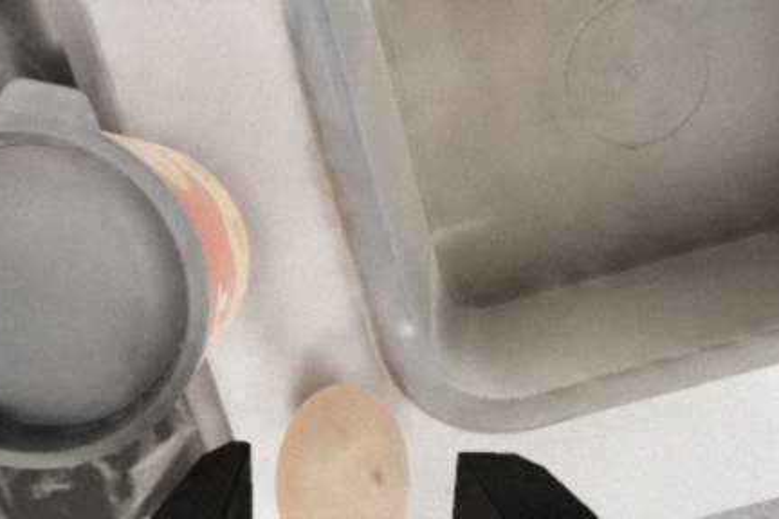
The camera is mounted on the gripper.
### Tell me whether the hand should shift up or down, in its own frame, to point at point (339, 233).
Move up.

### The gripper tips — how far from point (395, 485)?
Looks like 1.4 cm.

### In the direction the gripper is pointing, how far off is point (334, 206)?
About 3.8 cm along the axis.

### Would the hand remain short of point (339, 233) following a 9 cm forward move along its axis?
No

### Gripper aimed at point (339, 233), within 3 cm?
No

